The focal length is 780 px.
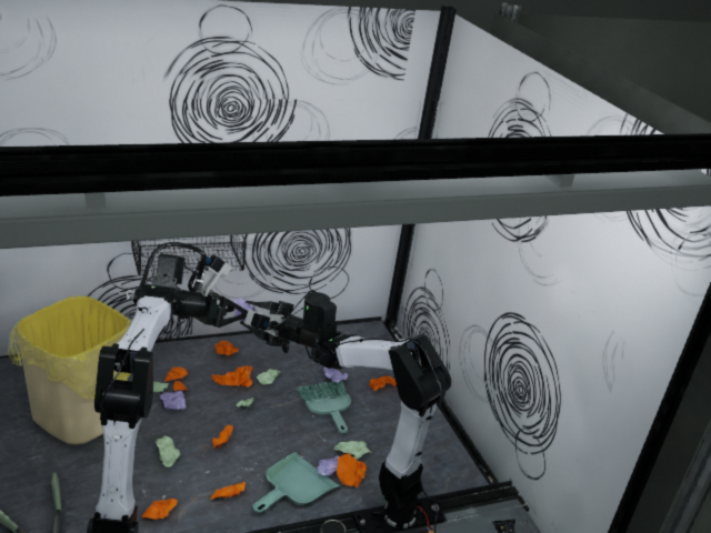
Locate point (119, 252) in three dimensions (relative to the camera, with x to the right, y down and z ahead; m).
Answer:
(-0.626, -0.037, 2.058)

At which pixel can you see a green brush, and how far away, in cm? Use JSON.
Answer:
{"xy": [336, 408], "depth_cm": 201.0}

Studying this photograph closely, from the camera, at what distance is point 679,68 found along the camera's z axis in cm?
235.4

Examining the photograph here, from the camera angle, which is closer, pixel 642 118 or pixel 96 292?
pixel 642 118

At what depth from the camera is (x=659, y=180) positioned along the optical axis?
110.6cm

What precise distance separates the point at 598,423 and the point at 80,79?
136.3cm

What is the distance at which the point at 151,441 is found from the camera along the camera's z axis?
1844 mm

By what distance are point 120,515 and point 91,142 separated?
901mm

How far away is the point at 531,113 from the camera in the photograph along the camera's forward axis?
5.529ft

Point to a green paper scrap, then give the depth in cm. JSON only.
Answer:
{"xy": [169, 451], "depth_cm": 180.0}

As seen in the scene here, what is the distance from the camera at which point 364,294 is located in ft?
7.878

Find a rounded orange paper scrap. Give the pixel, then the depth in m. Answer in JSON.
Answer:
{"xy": [348, 474], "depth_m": 1.805}

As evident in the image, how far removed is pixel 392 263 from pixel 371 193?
142.8 centimetres

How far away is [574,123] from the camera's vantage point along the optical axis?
5.070ft

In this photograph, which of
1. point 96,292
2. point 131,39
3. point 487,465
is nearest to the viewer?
point 131,39

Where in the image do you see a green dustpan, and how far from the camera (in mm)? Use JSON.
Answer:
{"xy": [289, 472], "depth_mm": 1807}

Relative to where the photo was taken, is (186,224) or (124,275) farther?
(124,275)

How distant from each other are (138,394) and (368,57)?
1058 mm

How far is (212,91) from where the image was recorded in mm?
1905

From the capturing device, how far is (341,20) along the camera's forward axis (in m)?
1.916

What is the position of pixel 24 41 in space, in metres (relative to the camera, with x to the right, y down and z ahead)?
(-0.727, -0.495, 1.707)
